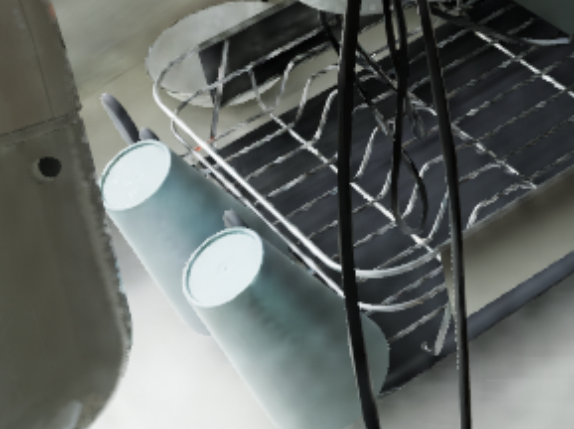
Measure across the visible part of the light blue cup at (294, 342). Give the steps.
True size ≈ 14.5 cm
Edges: (219, 232), (351, 424)
Size in the image = √((351 - 219)² + (424 - 232)²) = 233 px
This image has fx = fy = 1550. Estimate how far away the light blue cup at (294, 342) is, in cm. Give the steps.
Depth = focal length · true size / size in the image = 1550 · 14.5 / 233 = 96.5 cm
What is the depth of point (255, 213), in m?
1.047
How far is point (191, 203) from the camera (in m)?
0.981
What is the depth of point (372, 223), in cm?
111.3
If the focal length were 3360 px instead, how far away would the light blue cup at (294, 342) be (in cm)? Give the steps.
Depth = focal length · true size / size in the image = 3360 · 14.5 / 233 = 209.1 cm
